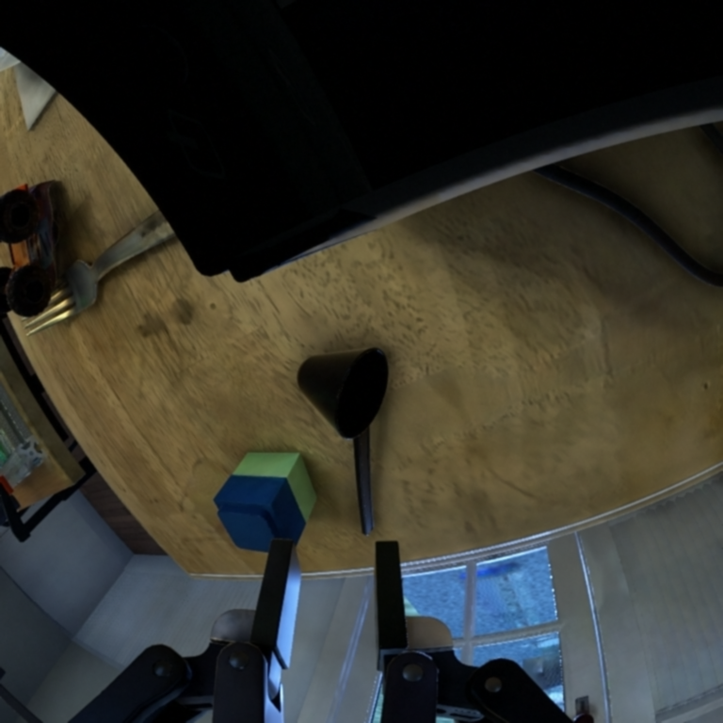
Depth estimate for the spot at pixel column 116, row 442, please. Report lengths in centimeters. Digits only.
22.2
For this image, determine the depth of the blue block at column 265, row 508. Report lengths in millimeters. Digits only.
149
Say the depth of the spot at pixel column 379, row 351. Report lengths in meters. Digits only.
0.141
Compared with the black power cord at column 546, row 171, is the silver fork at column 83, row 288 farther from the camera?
Yes
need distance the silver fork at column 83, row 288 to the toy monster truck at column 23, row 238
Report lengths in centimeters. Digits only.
5.0
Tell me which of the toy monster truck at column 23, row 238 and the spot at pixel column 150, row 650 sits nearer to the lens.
spot at pixel column 150, row 650
